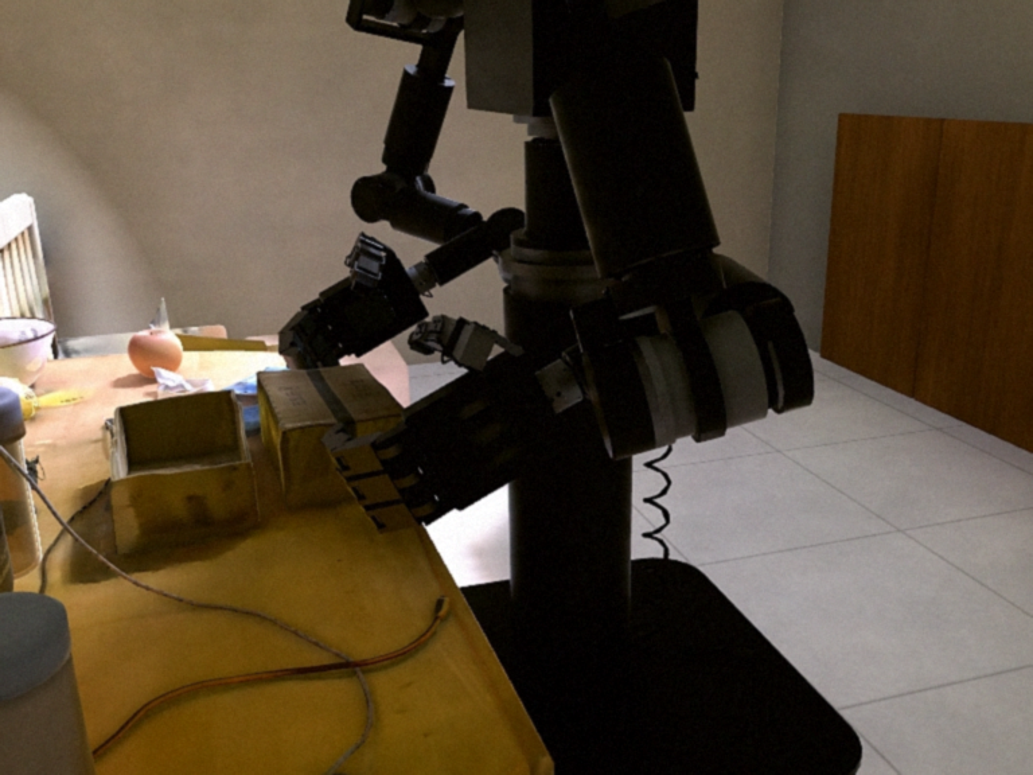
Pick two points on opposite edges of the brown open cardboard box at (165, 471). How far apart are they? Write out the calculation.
Physical size ≈ 12.8 cm
Edges: (111, 481), (251, 457)
Apparent size = √((251 - 111)² + (481 - 457)²) = 142 px
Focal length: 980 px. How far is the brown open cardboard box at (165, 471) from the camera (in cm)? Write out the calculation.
Depth = focal length × physical size / apparent size = 980 × 12.8 / 142 = 88.3 cm
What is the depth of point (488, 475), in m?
0.879
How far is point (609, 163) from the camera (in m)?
0.608
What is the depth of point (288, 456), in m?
1.003
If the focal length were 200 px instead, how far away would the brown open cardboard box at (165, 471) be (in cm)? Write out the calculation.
Depth = focal length × physical size / apparent size = 200 × 12.8 / 142 = 18.0 cm
